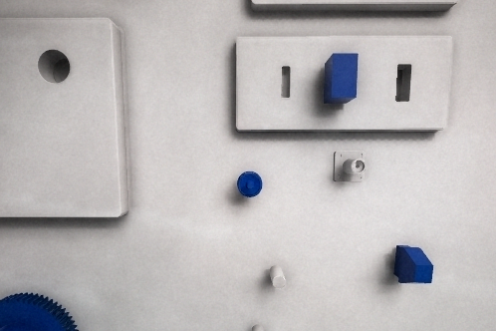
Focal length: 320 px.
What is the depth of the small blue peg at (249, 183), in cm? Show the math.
Real size ≈ 1.4 cm
Edge pixels: (249, 171), (249, 197)
Size in pixels = 197 - 171 = 26 px
Distance = focal length · real size / size in pixels = 320 · 1.4 / 26 = 17.2 cm
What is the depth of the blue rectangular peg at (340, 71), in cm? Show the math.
Real size ≈ 2.4 cm
Edge pixels: (339, 103), (341, 53)
Size in pixels = √((341 - 339)² + (103 - 53)²) = 50 px
Distance = focal length · real size / size in pixels = 320 · 2.4 / 50 = 15.4 cm
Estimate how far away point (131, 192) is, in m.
0.192
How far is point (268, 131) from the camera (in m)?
0.184
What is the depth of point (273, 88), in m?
0.176
